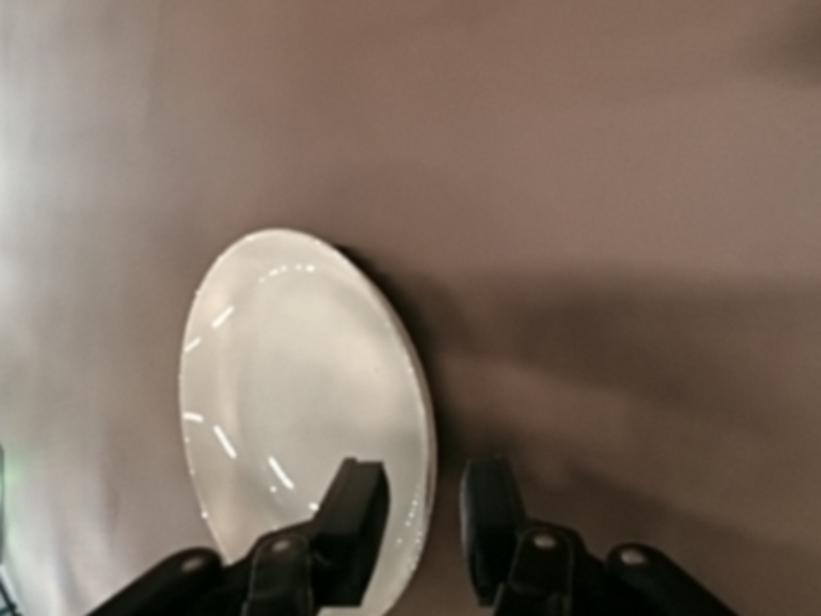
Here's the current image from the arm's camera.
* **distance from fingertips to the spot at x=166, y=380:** 28.7 cm
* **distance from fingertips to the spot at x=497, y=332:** 6.4 cm
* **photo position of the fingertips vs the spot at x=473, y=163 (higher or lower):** lower
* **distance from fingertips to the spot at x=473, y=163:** 12.9 cm
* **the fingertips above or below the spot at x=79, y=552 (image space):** above
